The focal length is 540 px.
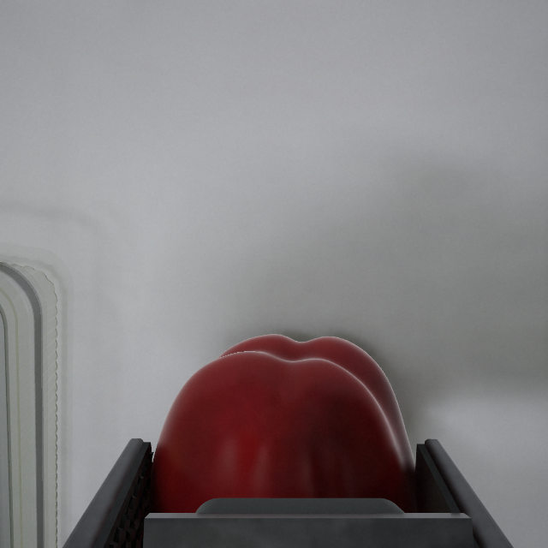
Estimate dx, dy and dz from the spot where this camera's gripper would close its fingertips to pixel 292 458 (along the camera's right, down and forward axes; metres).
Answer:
(0.002, -0.015, -0.025)

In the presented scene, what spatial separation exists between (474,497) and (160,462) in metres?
0.078

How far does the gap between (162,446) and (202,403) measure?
0.71 inches

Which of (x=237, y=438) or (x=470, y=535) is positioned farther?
(x=237, y=438)

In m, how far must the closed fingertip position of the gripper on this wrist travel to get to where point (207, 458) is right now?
0.032

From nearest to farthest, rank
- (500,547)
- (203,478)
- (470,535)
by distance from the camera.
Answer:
1. (470,535)
2. (500,547)
3. (203,478)

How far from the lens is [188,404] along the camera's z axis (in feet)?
0.462

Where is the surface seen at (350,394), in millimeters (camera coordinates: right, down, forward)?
(20, 31, 137)

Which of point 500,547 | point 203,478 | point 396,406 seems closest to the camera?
point 500,547

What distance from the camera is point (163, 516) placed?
45 millimetres

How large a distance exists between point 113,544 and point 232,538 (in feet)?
0.274

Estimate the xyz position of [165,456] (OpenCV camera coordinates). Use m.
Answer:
(-0.028, 0.048, 0.140)

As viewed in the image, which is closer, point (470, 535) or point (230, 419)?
point (470, 535)

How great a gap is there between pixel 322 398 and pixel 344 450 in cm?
1.3

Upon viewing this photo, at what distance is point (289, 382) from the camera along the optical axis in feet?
0.458

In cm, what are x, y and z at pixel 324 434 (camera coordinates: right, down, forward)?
(1.2, 3.9, 12.9)

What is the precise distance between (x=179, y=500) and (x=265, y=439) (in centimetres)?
2.6

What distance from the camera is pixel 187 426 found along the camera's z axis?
0.137 m

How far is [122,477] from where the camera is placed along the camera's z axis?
13.2 centimetres

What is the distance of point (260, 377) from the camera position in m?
0.141

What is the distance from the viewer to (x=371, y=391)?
0.150m

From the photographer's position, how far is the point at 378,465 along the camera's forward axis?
13.3 cm

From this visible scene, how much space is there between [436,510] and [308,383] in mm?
44

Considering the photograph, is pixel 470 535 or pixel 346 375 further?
pixel 346 375

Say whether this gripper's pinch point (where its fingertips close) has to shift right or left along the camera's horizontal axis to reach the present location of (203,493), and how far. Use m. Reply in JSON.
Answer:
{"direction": "left", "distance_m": 0.020}

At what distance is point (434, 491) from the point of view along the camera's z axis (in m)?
0.133
